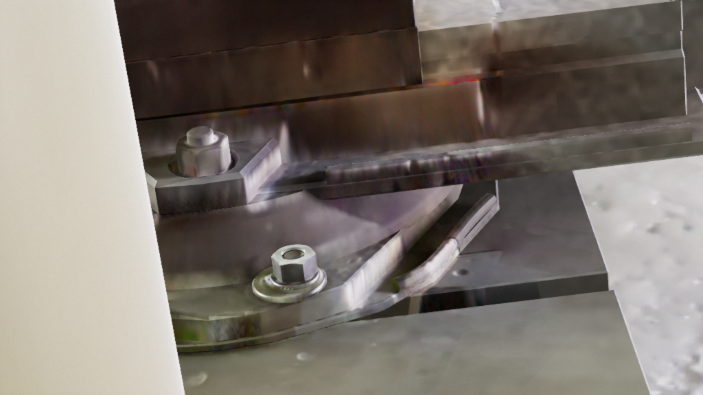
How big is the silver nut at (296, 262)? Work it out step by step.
Physical size ≈ 2.1 cm
Opposite edges: (272, 266), (316, 260)
Size in pixels = √((316 - 272)² + (266 - 260)²) = 44 px
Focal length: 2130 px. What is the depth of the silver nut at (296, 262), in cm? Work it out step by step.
Distance = focal length × physical size / size in pixels = 2130 × 2.1 / 44 = 101.7 cm
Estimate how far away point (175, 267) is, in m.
1.023
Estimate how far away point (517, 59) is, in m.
1.044
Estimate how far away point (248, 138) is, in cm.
104.9
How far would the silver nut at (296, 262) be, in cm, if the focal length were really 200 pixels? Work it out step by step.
Distance = focal length × physical size / size in pixels = 200 × 2.1 / 44 = 9.5 cm
